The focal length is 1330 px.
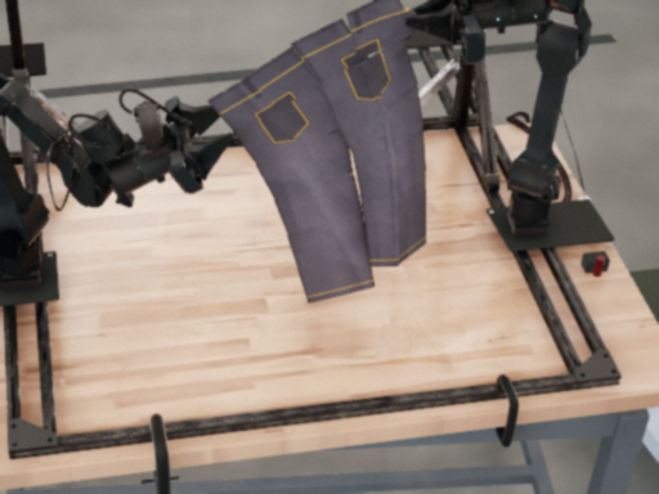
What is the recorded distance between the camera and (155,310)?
2.293 metres

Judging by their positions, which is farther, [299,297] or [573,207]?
[573,207]

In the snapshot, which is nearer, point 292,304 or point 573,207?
point 292,304

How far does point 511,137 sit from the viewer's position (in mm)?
2728

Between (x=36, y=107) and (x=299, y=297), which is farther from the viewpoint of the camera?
(x=299, y=297)

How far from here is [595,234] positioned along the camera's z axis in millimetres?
2465

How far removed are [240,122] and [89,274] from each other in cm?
49.4

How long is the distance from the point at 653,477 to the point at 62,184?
1502 mm

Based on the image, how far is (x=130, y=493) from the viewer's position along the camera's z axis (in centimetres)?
272.9

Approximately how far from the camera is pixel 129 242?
7.953ft

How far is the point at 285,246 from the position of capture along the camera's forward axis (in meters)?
2.436

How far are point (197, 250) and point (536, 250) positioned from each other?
62.5cm

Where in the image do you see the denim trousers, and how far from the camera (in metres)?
(282, 130), 2.050 metres

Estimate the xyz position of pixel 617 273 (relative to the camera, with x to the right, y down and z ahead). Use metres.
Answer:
(0.525, 0.048, 2.423)

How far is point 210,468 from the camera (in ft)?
9.876

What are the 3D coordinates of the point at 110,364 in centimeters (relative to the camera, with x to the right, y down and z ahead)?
(-36.2, 19.4, 219.1)

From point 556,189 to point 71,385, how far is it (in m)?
0.913

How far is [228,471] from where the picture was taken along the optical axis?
300.7cm
